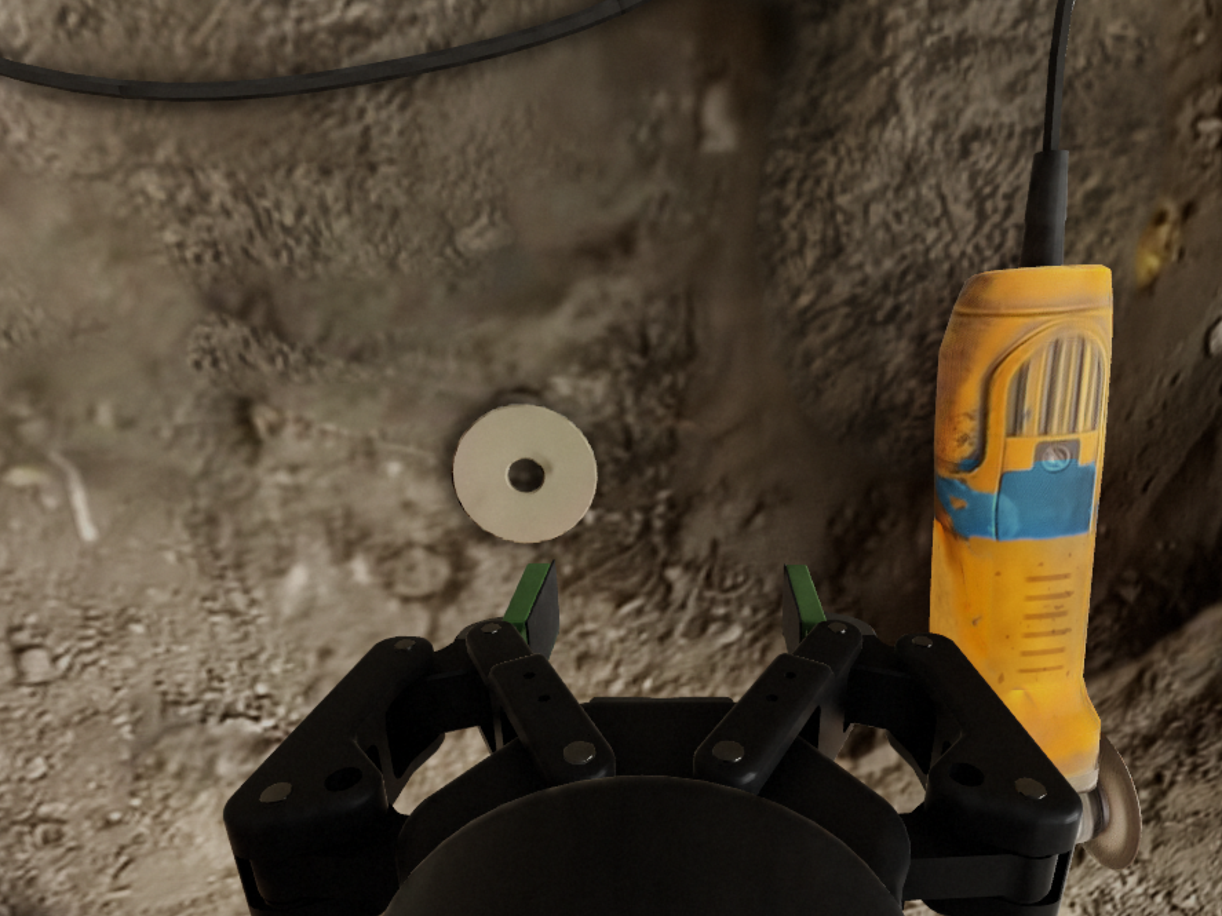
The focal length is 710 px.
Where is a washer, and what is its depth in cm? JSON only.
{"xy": [484, 478], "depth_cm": 30.5}
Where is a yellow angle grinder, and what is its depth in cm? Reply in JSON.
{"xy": [1028, 431], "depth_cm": 26.4}
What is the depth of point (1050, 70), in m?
0.25
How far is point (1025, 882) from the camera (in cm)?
11.6
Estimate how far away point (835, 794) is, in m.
0.12
